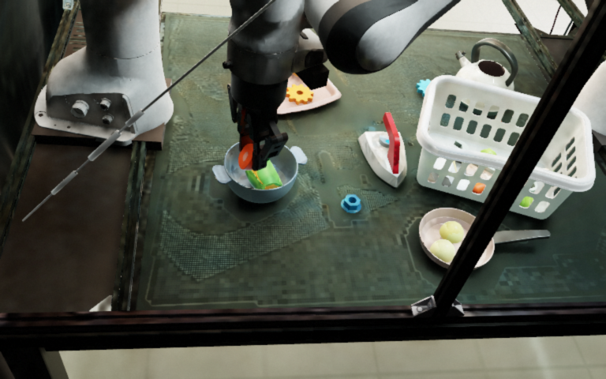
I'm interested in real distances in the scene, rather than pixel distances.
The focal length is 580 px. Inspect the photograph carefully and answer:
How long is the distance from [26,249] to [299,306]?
1.265 ft

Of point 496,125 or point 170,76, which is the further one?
point 170,76

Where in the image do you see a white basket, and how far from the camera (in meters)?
[435,104], 1.037 meters

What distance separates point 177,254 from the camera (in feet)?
2.72

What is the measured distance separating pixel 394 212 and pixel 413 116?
0.26 m

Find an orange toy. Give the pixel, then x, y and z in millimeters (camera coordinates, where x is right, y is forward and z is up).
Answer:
(247, 164), at (-81, 852, 36)

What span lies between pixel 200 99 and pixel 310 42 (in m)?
0.38

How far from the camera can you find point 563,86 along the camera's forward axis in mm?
509

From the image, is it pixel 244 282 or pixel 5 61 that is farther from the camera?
pixel 5 61

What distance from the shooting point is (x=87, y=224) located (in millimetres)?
847

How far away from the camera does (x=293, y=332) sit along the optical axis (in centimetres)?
77.5

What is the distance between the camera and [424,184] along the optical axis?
3.204 feet

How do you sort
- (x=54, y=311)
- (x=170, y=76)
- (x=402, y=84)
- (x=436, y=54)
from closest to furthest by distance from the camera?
(x=54, y=311) < (x=170, y=76) < (x=402, y=84) < (x=436, y=54)

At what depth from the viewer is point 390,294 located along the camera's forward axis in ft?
2.73

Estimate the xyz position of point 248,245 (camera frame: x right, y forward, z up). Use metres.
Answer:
(-0.080, 0.858, -0.082)

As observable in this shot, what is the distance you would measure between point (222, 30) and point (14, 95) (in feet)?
1.40

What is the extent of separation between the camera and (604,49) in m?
0.48

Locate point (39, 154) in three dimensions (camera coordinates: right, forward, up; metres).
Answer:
(-0.421, 0.928, 0.056)

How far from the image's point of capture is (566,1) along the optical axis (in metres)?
1.49
